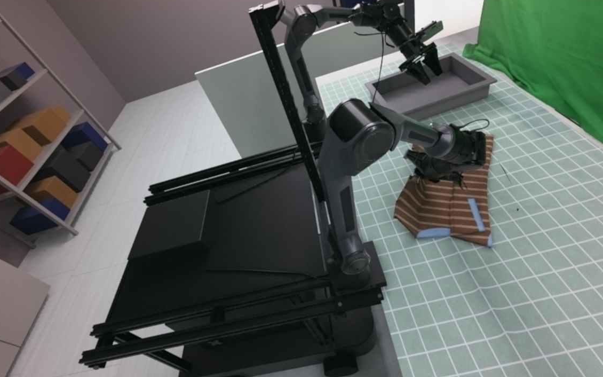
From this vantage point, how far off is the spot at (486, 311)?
60.6 centimetres
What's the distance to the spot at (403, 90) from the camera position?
122.8 centimetres
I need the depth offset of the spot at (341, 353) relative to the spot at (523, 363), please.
65.5 centimetres
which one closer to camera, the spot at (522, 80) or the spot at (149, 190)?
The spot at (522, 80)
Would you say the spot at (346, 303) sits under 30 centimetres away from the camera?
No
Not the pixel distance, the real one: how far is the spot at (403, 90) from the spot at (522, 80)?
40.5 centimetres
